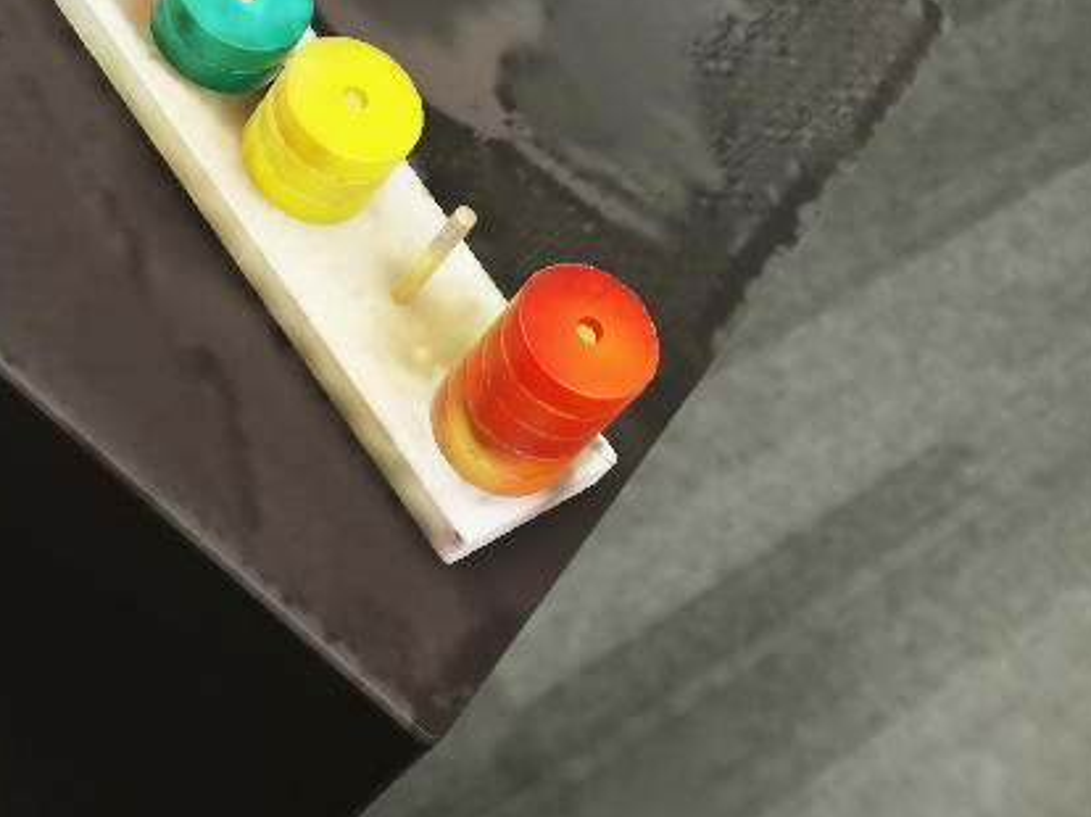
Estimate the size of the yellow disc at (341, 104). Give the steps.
True span ~ 3.7 cm
Edge pixels: (292, 55), (400, 163)
Span in the image = sqrt((400 - 292)**2 + (163 - 55)**2) = 153 px
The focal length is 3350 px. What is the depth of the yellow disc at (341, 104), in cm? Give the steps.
Depth = focal length * true span / span in the image = 3350 * 3.7 / 153 = 81.0 cm
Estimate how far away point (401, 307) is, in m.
0.818
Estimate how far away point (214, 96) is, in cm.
82.9
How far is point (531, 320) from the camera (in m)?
0.765
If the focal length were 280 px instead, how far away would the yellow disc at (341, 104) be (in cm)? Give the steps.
Depth = focal length * true span / span in the image = 280 * 3.7 / 153 = 6.8 cm
